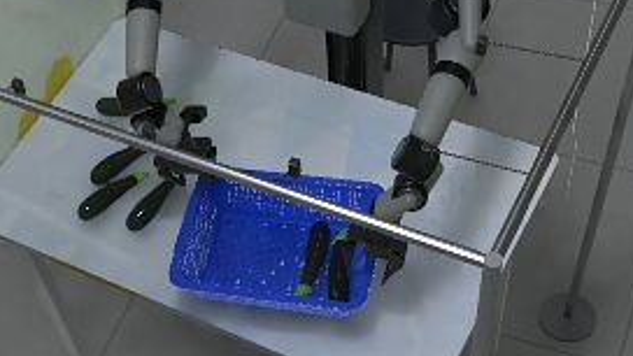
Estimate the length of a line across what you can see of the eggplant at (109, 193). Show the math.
True size ≈ 15.5 cm
Opposite edges: (79, 217), (136, 172)
Size in the image = √((136 − 79)² + (217 − 172)²) = 73 px
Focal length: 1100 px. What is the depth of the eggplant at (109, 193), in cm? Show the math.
Depth = focal length × true size / size in the image = 1100 × 15.5 / 73 = 233.6 cm
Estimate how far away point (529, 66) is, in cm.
320.7
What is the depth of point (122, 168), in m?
2.27
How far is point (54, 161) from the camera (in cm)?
233.3
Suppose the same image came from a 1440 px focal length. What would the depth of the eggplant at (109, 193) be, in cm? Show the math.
Depth = focal length × true size / size in the image = 1440 × 15.5 / 73 = 305.8 cm
